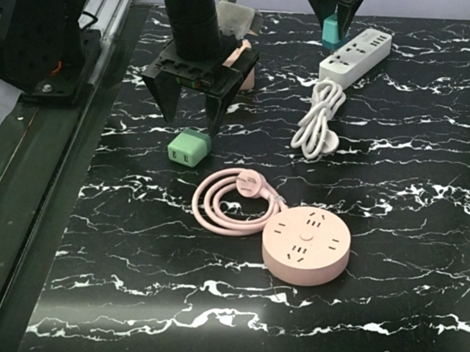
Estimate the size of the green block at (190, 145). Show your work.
Physical size ≈ 5.3 cm
Edges: (175, 161), (203, 133)
Size in pixels = √((203 - 175)² + (161 - 133)²) = 40 px
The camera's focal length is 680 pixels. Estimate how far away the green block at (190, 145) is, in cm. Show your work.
Depth = focal length × physical size / size in pixels = 680 × 5.3 / 40 = 90.1 cm
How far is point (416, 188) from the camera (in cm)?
89.8
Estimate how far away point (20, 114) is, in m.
0.966
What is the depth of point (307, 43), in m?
1.176
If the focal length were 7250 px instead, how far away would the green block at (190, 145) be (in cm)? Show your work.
Depth = focal length × physical size / size in pixels = 7250 × 5.3 / 40 = 960.6 cm
